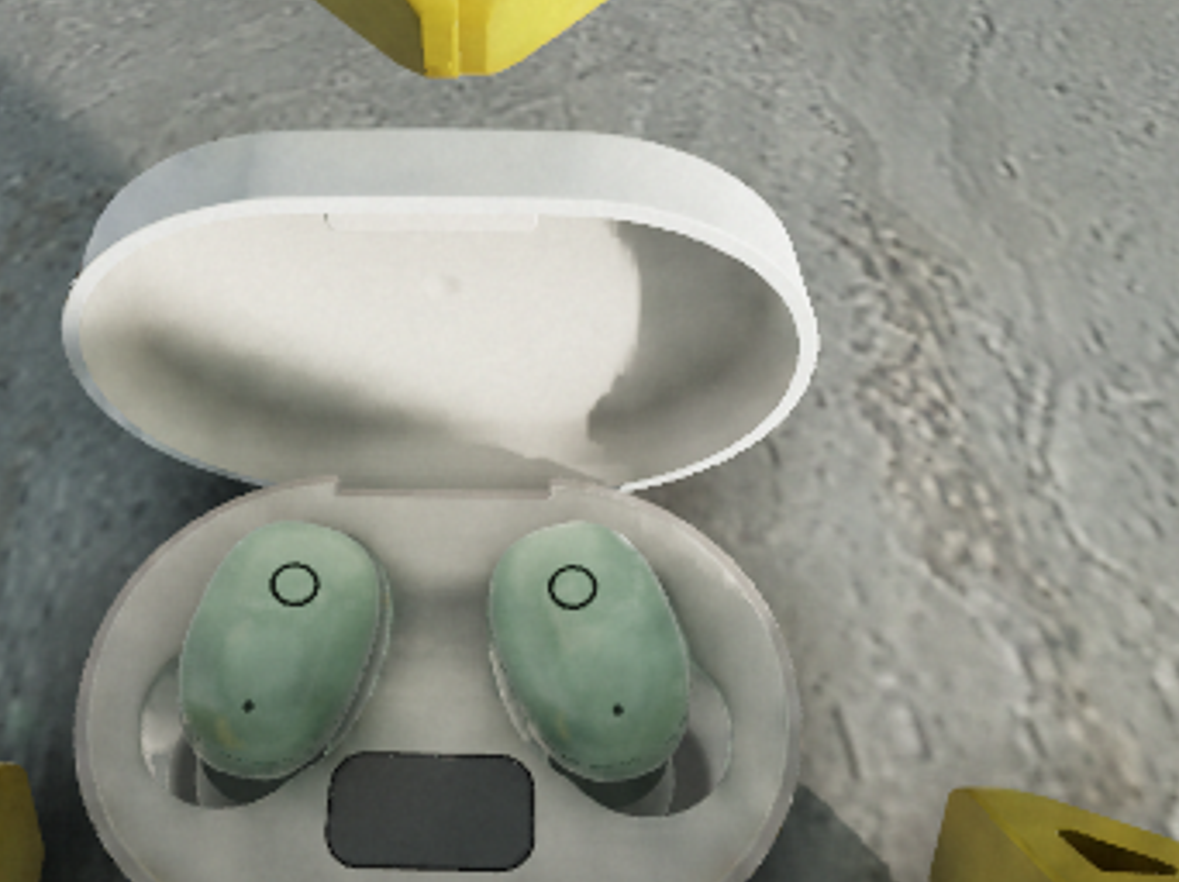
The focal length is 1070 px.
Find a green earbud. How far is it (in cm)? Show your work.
Pixel: (594, 690)
Edges: (514, 701), (681, 645)
Apparent size = √((681 - 514)² + (701 - 645)²) = 176 px
Real size ≈ 1.4 cm
Depth = focal length · real size / apparent size = 1070 · 1.4 / 176 = 8.5 cm
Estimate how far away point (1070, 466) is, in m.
0.12
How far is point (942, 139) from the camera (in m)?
0.15
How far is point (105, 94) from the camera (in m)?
0.16
